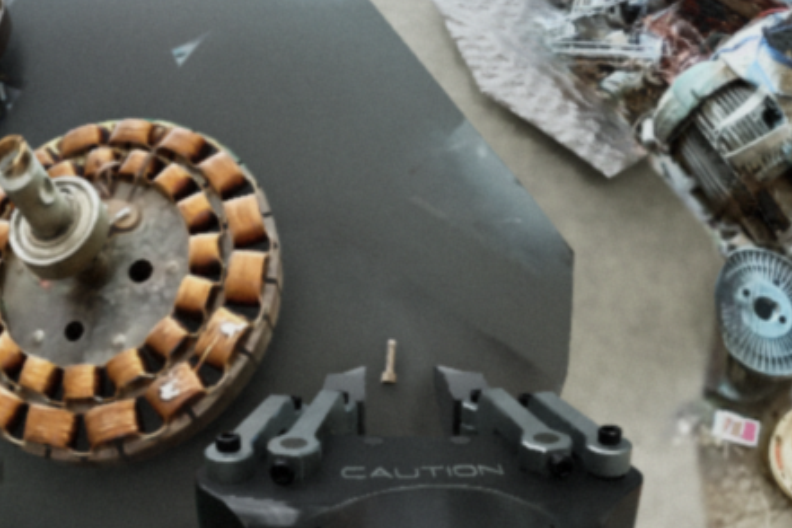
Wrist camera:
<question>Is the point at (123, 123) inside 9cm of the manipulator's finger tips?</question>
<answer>no</answer>
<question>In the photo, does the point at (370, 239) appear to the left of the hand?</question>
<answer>yes</answer>
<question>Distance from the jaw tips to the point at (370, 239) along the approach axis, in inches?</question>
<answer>That'd be 1.7in.</answer>
